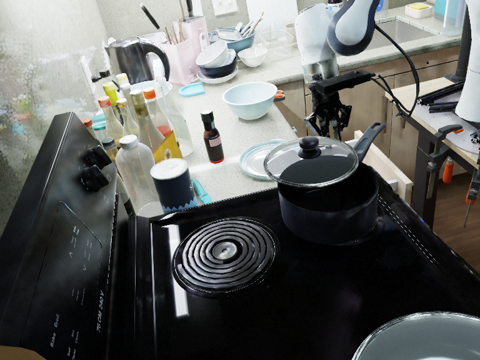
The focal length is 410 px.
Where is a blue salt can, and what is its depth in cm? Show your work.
Position in the image: (175, 172)
Endpoints: (155, 189), (191, 180)
Span in pixels = √((191 - 155)² + (189 - 180)²) = 37 px
Physical span ≈ 8.3 cm
Depth = focal length · physical span / span in pixels = 410 · 8.3 / 37 = 92.0 cm
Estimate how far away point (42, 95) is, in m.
0.905
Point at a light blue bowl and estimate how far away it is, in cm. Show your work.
Position in the image: (247, 104)
Endpoints: (223, 100), (273, 100)
Span in pixels = 273 - 223 = 50 px
Physical span ≈ 16.2 cm
Depth = focal length · physical span / span in pixels = 410 · 16.2 / 50 = 132.8 cm
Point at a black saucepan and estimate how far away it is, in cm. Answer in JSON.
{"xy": [353, 208], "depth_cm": 71.3}
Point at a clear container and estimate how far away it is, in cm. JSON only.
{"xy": [276, 42], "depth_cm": 177.9}
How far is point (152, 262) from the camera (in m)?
0.806
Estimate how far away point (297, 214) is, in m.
0.747
